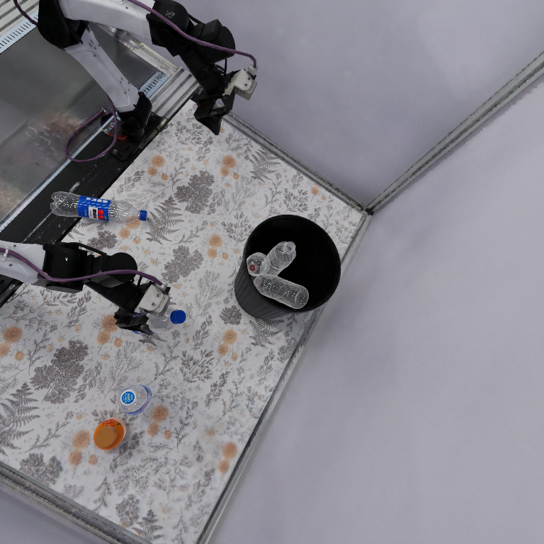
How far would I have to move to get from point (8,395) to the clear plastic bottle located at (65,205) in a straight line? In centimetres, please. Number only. 47.8
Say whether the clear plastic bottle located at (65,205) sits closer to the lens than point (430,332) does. No
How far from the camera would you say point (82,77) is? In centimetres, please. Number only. 113.4
